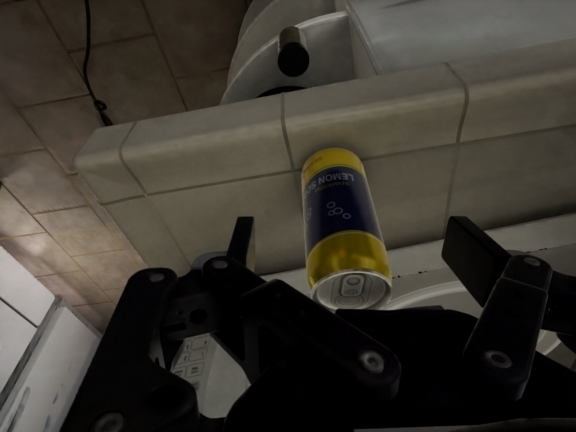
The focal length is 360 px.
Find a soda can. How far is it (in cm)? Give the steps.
Position in the image: (340, 211)
Endpoints: (304, 232), (379, 227)
Size in the image = √((379 − 304)² + (232 − 227)²) = 75 px
Actual size ≈ 5.6 cm
Depth = focal length × actual size / size in the image = 360 × 5.6 / 75 = 26.9 cm
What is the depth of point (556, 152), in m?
0.34
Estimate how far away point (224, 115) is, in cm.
34.4
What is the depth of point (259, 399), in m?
0.07
